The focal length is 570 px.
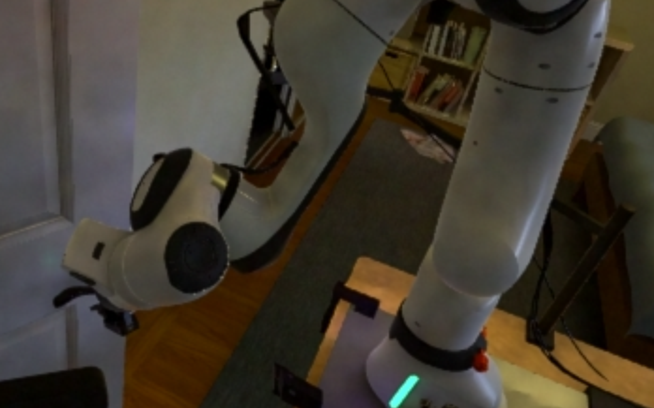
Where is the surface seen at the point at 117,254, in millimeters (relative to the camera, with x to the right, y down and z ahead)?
(-235, 56, 604)

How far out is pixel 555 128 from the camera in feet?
2.105

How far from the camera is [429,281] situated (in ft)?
2.651

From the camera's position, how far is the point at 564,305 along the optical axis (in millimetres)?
1108

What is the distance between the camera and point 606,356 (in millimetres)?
1172

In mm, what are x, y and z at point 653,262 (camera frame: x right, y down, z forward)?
(1088, 200, 2139)

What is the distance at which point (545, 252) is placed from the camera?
2.959 ft

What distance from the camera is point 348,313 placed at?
106.3 centimetres

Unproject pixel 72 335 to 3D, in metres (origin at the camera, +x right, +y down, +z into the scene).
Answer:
(-0.465, 0.239, 0.972)

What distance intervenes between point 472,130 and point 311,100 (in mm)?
214

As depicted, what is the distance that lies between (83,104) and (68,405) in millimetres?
454

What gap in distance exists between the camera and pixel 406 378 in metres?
0.857

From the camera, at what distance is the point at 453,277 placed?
677mm

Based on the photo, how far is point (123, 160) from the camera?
0.832m
